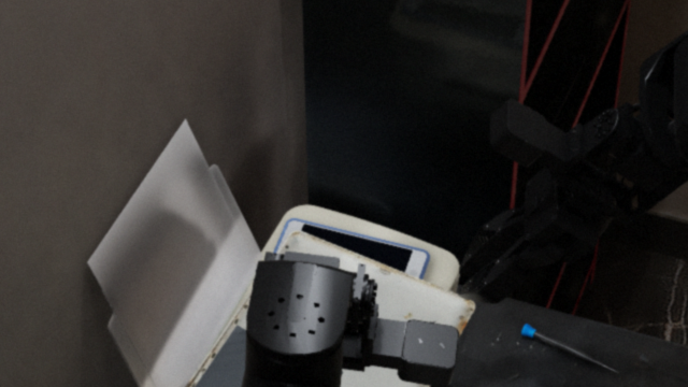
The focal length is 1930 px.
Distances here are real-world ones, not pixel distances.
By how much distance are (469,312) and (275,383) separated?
581 millimetres

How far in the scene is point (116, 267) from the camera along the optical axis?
1865mm

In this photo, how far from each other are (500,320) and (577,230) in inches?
15.06

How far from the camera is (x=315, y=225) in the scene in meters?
2.115

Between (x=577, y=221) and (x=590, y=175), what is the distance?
0.156 feet

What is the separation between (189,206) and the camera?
1.968m

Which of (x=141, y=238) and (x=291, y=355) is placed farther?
(x=141, y=238)

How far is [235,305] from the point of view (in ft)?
6.705

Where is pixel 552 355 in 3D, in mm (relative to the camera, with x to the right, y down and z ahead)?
(231, 180, 2147)

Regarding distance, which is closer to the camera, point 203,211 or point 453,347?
point 453,347

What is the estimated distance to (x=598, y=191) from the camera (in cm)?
182.9

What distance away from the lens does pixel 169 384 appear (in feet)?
6.384

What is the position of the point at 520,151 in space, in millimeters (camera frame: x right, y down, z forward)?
(162, -39, 1763)

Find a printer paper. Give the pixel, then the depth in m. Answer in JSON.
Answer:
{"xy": [159, 303], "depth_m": 1.928}

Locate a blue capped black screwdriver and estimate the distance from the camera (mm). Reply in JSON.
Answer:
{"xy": [585, 357], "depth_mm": 2134}

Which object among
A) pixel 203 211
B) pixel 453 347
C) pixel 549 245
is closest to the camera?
pixel 453 347

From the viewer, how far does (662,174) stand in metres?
1.771

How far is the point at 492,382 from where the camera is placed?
6.963 ft

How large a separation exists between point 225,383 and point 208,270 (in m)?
0.120
